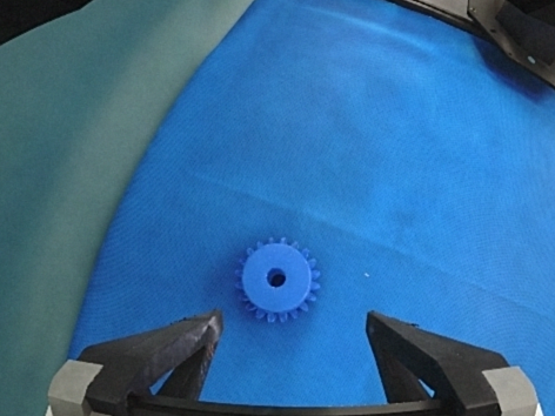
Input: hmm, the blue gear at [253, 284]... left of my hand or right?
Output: left
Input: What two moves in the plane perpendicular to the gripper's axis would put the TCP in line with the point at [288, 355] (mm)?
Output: 7 mm to the left / 92 mm down
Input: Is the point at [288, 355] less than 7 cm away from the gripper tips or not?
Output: no
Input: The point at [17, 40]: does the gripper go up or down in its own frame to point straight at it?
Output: up
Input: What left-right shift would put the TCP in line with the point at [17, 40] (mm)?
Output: 184 mm to the left
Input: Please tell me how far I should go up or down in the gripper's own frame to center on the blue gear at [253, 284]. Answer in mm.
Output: 18 mm down
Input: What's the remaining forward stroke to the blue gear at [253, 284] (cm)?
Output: 6.5 cm
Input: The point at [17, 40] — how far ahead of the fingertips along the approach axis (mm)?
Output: 32 mm
